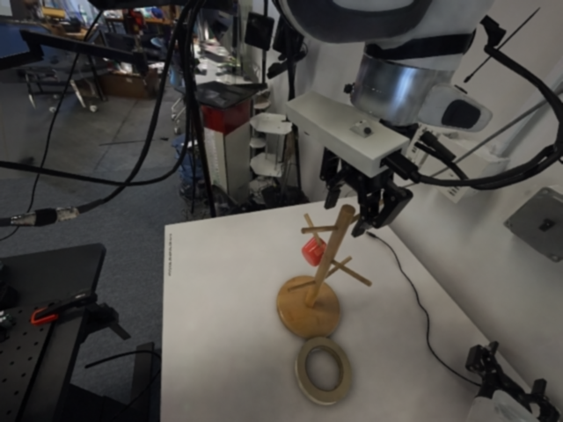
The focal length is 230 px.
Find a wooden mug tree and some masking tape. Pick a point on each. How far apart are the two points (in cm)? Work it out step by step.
Wooden mug tree: at (311, 316), depth ≈ 56.5 cm
Masking tape: at (310, 394), depth ≈ 44.4 cm
Difference in the image plane ≈ 9.8 cm
Depth difference = 56.5 - 44.4 = 12.1 cm
Straight-line distance = √(difference in the image plane² + depth difference²) = √(9.8² + 12.1²) = 15.6 cm
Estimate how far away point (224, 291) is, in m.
0.602
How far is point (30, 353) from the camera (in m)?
0.413
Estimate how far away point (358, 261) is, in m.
0.717
